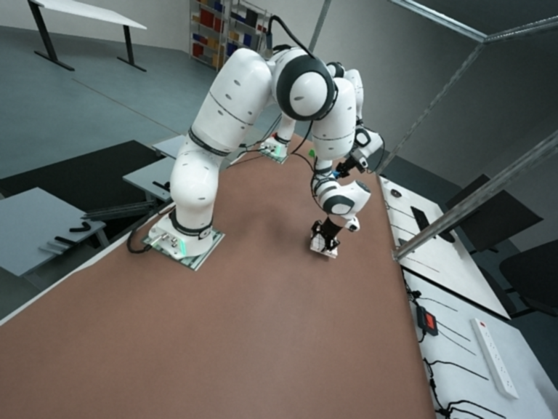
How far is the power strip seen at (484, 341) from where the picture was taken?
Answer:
Close to 85.9 cm.
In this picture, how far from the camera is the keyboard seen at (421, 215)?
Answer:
Around 162.4 cm.
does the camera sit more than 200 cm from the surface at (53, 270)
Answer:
No.
